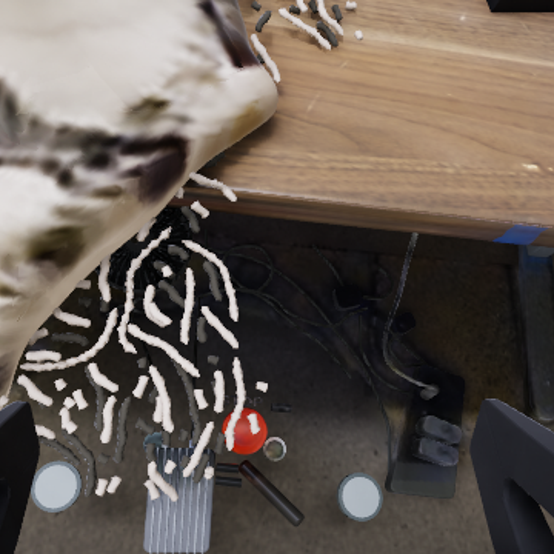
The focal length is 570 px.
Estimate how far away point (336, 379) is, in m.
1.154
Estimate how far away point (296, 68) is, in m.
0.315
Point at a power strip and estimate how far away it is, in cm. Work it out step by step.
Pixel: (410, 473)
Opposite edges: (419, 495), (433, 368)
Apparent size = sqrt((433 - 419)^2 + (495 - 368)^2) = 128 px
Actual size: about 24.7 cm
Depth = focal length * actual size / apparent size = 570 * 24.7 / 128 = 110.0 cm
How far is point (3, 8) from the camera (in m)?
0.216
